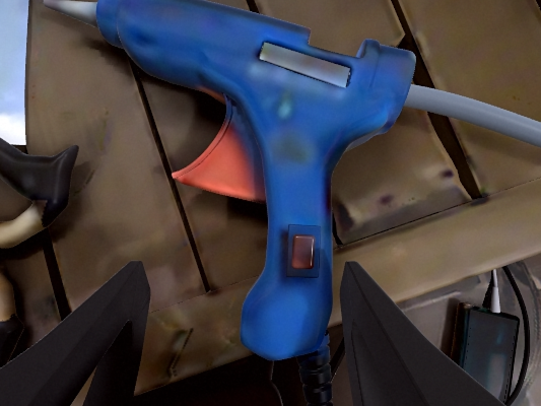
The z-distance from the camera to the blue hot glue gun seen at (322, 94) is 11 centimeters.
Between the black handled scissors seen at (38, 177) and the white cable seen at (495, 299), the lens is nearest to the black handled scissors.
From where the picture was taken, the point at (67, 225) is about 13 centimeters away.
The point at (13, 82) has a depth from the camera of 14 centimeters.
